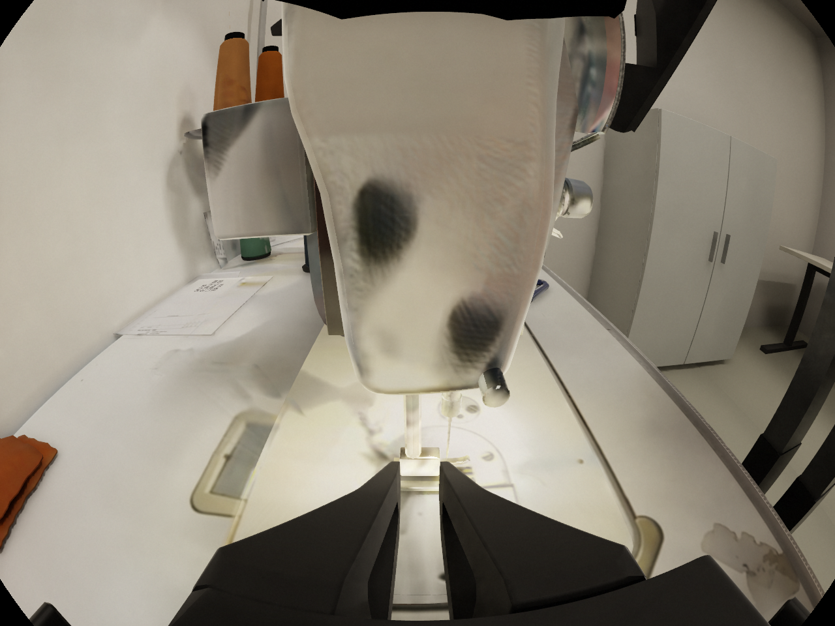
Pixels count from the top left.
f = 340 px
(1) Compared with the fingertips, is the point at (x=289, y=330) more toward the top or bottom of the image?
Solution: Top
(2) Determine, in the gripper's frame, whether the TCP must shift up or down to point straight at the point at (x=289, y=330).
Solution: up
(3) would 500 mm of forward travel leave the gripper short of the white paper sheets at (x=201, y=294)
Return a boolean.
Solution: False
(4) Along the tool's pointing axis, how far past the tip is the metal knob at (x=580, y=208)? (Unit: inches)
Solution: 1.3
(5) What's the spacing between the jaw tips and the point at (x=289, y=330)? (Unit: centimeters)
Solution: 21.1
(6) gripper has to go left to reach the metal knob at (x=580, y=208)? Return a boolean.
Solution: False
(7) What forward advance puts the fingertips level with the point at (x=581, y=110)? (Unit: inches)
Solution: 0.4
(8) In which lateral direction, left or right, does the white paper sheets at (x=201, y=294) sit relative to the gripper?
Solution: left
